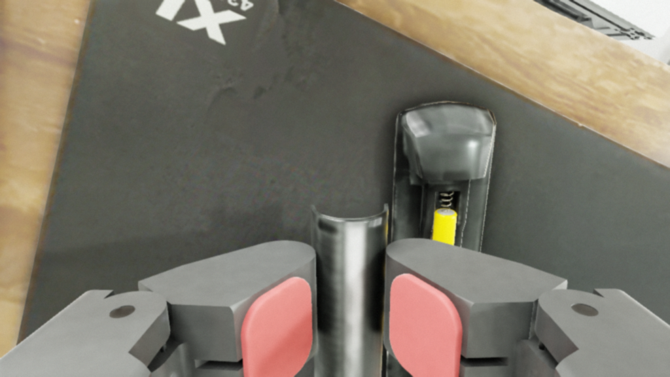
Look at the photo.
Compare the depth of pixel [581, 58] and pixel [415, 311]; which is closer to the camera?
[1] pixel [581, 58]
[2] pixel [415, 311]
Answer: [2]
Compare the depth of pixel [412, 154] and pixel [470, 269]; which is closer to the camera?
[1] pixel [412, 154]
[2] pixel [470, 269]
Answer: [2]
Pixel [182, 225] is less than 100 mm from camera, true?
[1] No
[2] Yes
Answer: [1]
